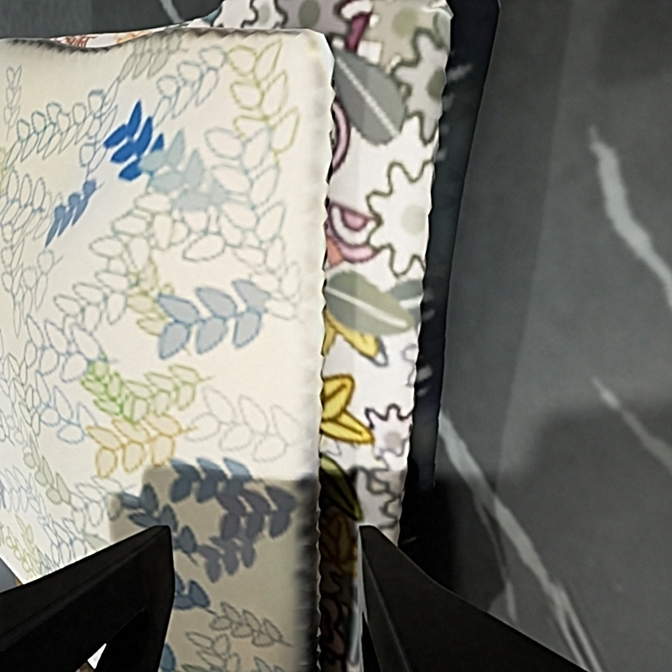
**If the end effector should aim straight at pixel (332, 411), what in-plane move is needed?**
right: 1.1 cm, then up: 0.1 cm

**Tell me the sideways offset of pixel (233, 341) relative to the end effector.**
left: 1.4 cm

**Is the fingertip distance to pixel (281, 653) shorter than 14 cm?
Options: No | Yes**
Yes

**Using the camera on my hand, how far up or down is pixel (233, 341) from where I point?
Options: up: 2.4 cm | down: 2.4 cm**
up: 2.4 cm

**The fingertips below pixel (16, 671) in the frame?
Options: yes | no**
no

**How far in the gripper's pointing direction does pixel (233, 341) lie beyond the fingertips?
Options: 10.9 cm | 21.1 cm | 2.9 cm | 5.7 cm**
5.7 cm

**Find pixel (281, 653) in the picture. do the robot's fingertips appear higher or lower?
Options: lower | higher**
higher

